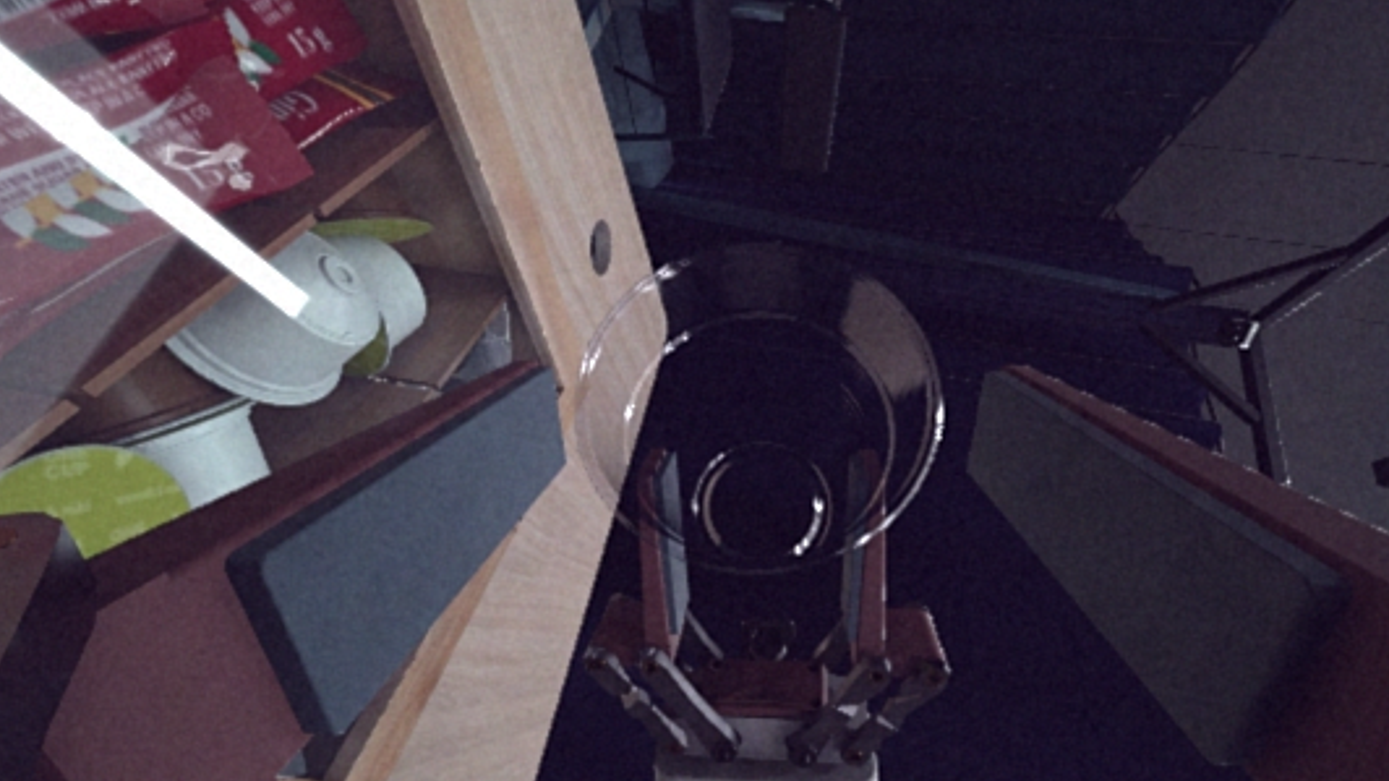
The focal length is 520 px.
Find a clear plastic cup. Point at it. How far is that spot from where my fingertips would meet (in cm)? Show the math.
Where the fingertips would meet: at (765, 396), depth ≈ 10.7 cm
Clear plastic cup: at (727, 374), depth ≈ 14.8 cm
Ahead = object depth - fingertip depth = 14.8 - 10.7 = 4.1 cm
Right of the fingertips ≈ -0.9 cm
Down from the fingertips ≈ -1.1 cm
Straight-line distance = sqrt(ahead^2 + right^2 + down^2) = sqrt(4.1^2 + (-0.9)^2 + (-1.1)^2) = 4.3 cm
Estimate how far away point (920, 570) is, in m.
1.466
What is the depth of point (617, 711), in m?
1.316
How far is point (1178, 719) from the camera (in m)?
0.048
